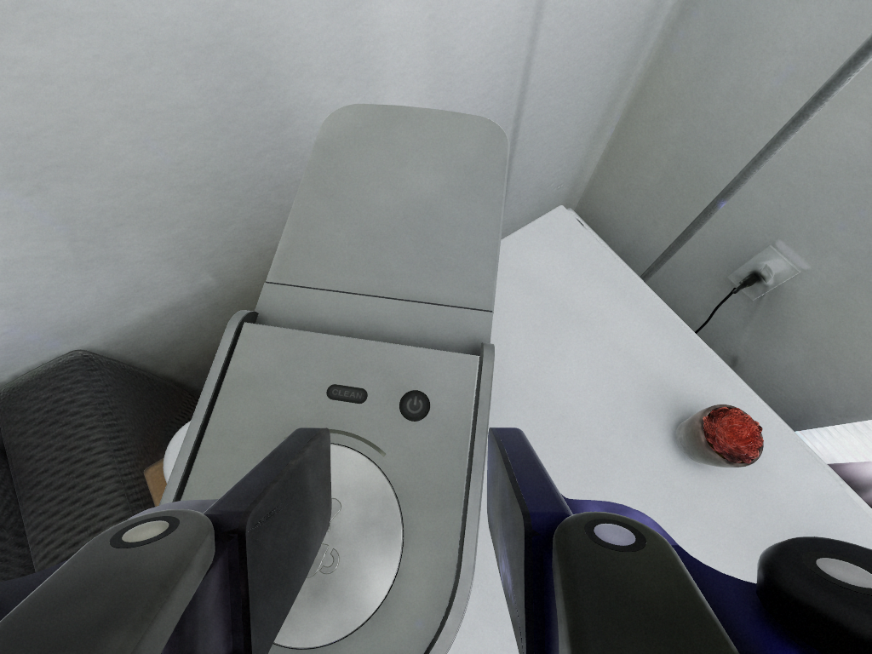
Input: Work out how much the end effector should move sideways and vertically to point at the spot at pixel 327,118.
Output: left: 5.6 centimeters, up: 14.1 centimeters
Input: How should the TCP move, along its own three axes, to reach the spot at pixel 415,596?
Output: left: 0.1 centimeters, down: 5.8 centimeters, forward: 3.6 centimeters
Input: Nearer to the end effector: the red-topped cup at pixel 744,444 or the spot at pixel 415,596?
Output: the spot at pixel 415,596
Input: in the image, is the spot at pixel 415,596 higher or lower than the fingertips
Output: lower
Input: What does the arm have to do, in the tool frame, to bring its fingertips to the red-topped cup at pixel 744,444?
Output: right: 29.6 centimeters, down: 9.8 centimeters, forward: 27.6 centimeters
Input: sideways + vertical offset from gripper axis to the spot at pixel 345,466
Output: left: 2.7 centimeters, down: 2.2 centimeters
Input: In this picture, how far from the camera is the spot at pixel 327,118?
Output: 22.4 centimeters
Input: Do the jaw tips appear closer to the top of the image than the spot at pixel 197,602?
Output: yes
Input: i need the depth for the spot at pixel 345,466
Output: 14.2 centimeters
